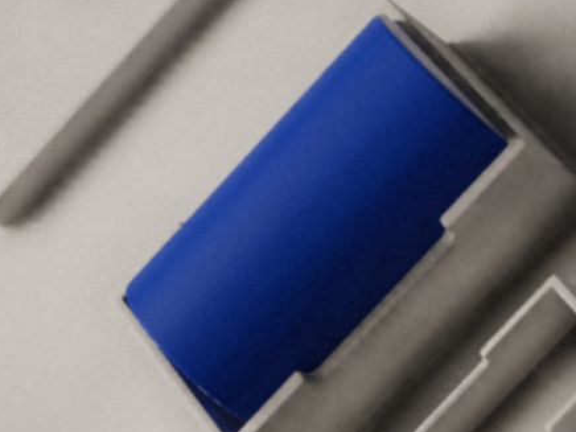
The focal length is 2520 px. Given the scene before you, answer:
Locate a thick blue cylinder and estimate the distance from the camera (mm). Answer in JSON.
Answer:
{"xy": [315, 260], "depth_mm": 371}

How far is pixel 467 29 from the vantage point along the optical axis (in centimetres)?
40.7

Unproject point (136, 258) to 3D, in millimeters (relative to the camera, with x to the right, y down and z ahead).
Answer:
(-26, 7, 429)

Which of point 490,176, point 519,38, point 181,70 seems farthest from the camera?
point 181,70

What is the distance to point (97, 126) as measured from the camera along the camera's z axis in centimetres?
44.1

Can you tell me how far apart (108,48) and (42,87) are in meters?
0.015

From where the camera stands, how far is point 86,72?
0.438 meters

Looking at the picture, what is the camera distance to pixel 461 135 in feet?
1.206

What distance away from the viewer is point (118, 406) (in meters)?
0.420

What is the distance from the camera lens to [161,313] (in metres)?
0.378

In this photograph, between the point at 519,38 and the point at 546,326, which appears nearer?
the point at 546,326

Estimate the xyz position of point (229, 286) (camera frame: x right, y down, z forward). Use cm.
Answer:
(-0.9, 1.0, 37.4)

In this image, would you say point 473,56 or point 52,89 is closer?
point 473,56

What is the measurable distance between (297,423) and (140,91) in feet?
0.274

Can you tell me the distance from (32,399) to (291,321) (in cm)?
7.4

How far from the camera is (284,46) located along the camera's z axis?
1.399 ft

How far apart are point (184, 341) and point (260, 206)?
0.023 meters

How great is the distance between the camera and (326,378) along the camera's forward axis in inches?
14.91
